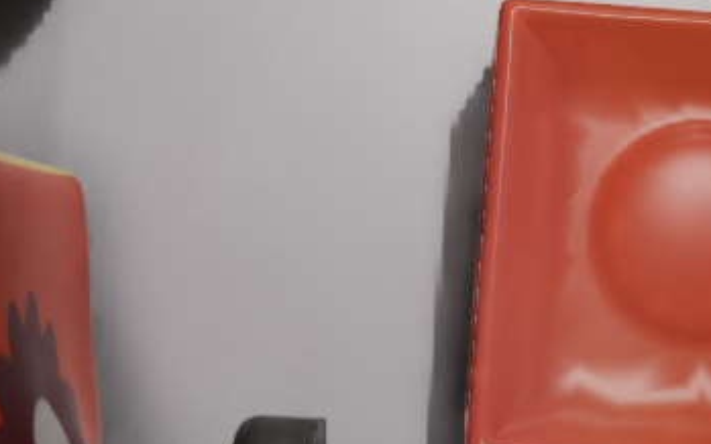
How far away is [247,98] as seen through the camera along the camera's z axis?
269 mm

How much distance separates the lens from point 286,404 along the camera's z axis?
26.8cm

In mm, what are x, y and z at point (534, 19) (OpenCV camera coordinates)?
(20, -23, 214)

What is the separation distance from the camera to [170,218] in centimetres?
26.9

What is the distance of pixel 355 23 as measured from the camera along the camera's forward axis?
0.27 m

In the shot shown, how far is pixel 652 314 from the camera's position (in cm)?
21.5

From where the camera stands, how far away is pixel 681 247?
0.702 feet

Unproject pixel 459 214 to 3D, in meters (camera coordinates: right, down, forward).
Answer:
(0.015, -0.001, 0.267)

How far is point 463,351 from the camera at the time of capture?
0.874 feet

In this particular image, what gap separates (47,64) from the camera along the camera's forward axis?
271 millimetres

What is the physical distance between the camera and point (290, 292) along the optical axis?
26.8 cm
